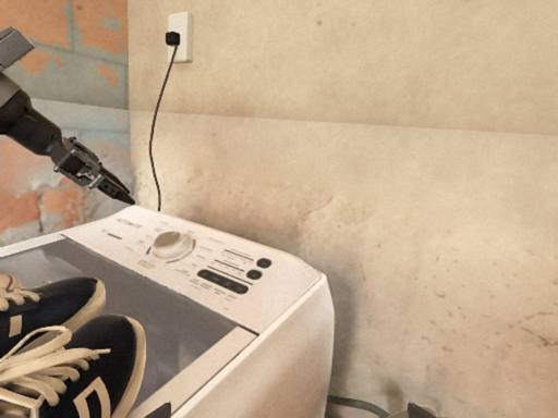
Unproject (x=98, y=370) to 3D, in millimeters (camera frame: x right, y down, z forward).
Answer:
(-158, 142, 278)

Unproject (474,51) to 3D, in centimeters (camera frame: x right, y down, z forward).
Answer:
(30.4, -24.5, 49.4)

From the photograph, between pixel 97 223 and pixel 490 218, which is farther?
pixel 97 223

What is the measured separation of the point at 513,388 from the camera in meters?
0.52

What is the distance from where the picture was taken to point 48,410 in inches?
8.63

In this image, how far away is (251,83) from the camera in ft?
2.42

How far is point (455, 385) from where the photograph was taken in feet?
1.88

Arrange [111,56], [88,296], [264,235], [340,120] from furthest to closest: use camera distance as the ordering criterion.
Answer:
[111,56], [264,235], [340,120], [88,296]

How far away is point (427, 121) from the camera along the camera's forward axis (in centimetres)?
54.3

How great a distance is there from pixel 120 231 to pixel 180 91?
1.384 feet

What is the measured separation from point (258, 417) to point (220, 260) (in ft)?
0.82

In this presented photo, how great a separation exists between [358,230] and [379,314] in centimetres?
17.3

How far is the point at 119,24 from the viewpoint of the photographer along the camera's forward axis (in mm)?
936

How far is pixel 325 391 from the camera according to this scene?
56.1cm

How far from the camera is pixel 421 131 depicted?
0.54m

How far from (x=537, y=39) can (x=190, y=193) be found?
2.575ft

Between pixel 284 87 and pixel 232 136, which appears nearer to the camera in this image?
pixel 284 87
